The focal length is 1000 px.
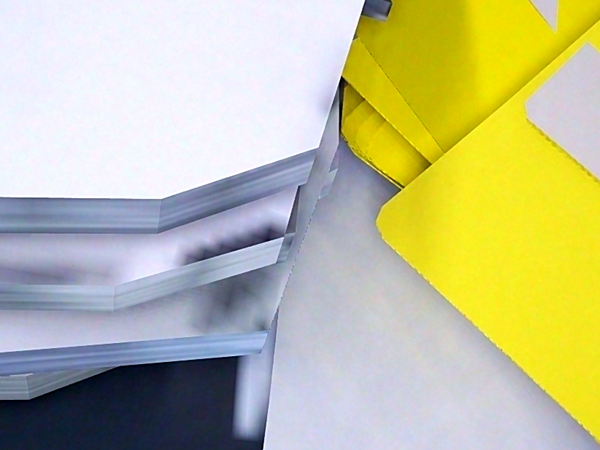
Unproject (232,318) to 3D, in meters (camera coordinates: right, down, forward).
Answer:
(-0.012, 0.017, 0.179)

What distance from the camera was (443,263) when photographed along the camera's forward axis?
195mm

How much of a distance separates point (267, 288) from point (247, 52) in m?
0.043

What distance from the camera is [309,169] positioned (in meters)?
0.168

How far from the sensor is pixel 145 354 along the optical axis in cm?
17.9

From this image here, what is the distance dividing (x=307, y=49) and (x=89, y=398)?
8.3cm

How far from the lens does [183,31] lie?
0.561 ft

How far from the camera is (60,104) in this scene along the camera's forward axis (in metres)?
0.159

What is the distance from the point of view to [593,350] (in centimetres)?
19.0

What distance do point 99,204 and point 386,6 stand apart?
0.102m

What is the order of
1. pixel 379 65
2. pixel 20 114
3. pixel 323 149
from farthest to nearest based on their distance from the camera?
1. pixel 379 65
2. pixel 323 149
3. pixel 20 114

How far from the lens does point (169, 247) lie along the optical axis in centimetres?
16.1

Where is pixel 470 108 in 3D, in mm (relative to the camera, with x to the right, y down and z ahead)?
(38, -26, 223)

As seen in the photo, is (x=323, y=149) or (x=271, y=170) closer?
(x=271, y=170)

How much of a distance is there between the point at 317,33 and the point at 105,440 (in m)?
0.089

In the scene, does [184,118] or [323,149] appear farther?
[323,149]

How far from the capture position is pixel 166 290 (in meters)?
0.165
